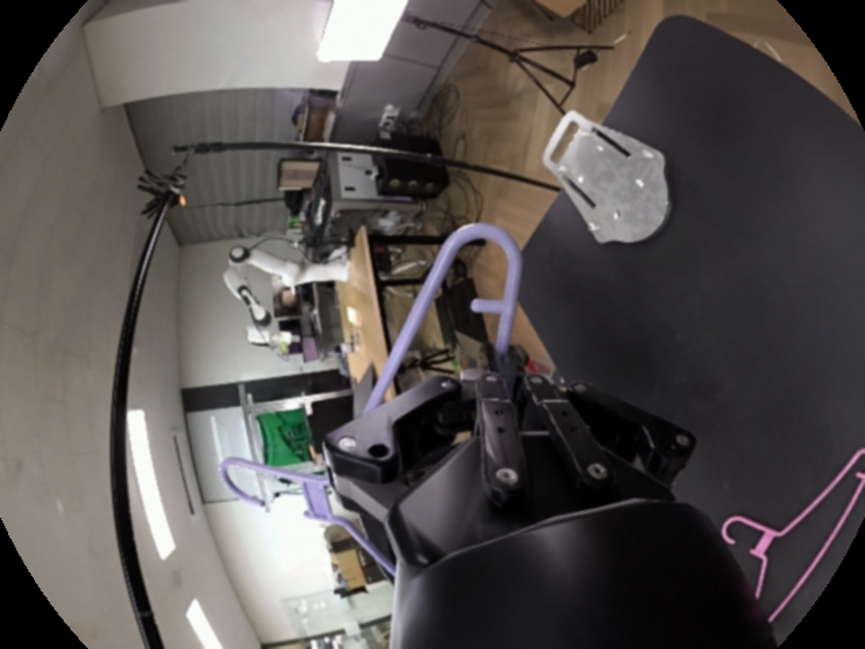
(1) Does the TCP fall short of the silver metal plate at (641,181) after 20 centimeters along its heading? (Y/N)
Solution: Y
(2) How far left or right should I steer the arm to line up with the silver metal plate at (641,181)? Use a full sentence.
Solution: Measured left/right from the fingertips, the silver metal plate at (641,181) sits 28.1 centimeters right.
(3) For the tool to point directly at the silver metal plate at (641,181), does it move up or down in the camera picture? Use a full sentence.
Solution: Seen from the hand camera, aiming at the silver metal plate at (641,181) calls for a shift up.
